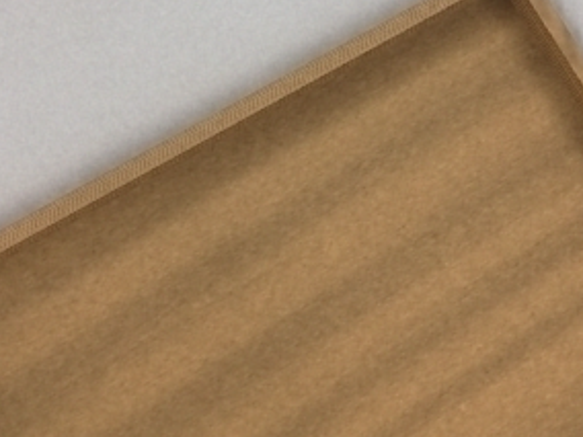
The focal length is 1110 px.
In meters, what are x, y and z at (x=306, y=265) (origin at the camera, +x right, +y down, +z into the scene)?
(0.007, 0.020, 0.475)

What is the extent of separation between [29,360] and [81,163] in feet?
0.284

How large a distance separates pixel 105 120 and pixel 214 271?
0.083m

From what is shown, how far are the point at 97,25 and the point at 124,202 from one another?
0.082m

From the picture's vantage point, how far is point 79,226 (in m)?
0.472

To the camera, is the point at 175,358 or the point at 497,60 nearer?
the point at 175,358

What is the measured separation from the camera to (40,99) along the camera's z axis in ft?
1.604

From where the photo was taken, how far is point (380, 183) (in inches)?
19.04

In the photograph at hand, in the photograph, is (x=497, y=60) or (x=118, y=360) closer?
(x=118, y=360)

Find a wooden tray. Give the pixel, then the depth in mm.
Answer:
(565, 64), 486 mm

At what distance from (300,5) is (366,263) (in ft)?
0.402

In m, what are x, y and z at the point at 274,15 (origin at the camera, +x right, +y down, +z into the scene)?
(-0.008, -0.091, 0.503)

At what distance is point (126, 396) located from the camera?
1.510ft

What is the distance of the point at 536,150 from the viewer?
1.611 ft

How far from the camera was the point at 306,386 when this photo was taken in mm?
466

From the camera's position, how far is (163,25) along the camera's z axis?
19.63 inches

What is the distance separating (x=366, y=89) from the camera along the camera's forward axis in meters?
0.491
